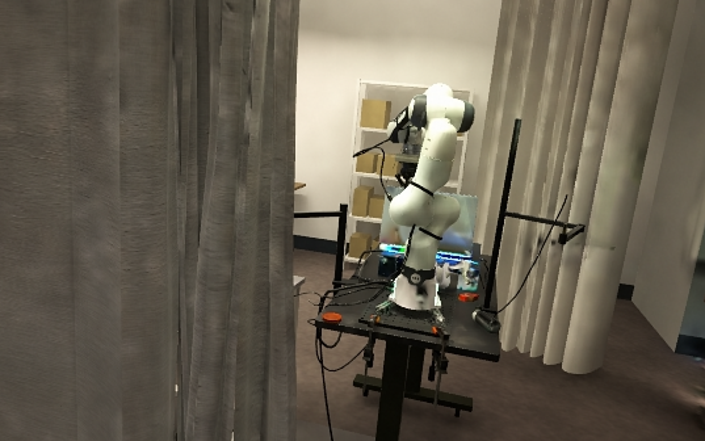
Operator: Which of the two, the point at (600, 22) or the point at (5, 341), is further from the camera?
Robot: The point at (600, 22)
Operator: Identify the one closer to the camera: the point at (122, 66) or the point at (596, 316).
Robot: The point at (122, 66)
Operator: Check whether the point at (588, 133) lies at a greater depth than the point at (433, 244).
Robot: Yes
